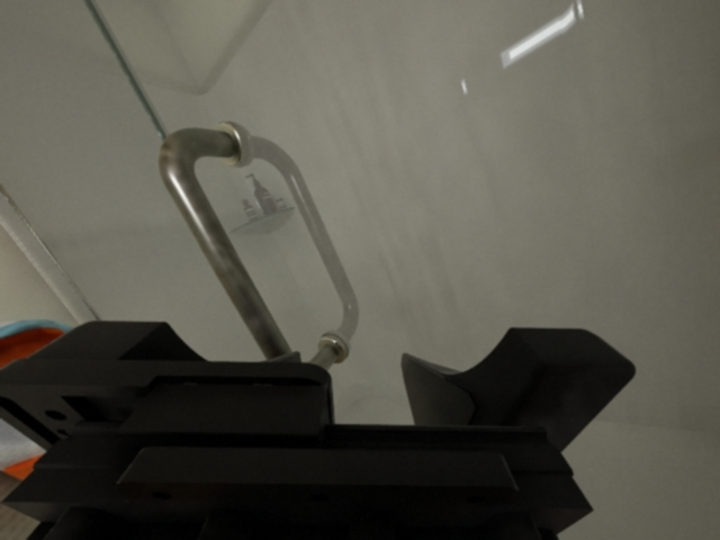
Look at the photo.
In the real scene, pixel (207, 449) and pixel (299, 501) are separated by 1.4 cm, point to point.
Pixel (430, 374) has a depth from the camera of 9.9 cm.
Pixel (170, 465) lies at roughly 2.7 cm from the camera.
Pixel (29, 417) sits 4.2 cm from the camera.
The real-world distance between pixel (170, 465) and pixel (228, 245) is approximately 14.7 cm.
The range from the camera to pixel (299, 501) is 2.9 cm.
Pixel (469, 477) lies at roughly 2.7 cm from the camera.
The distance of pixel (430, 374) from pixel (29, 417) is about 11.3 cm.
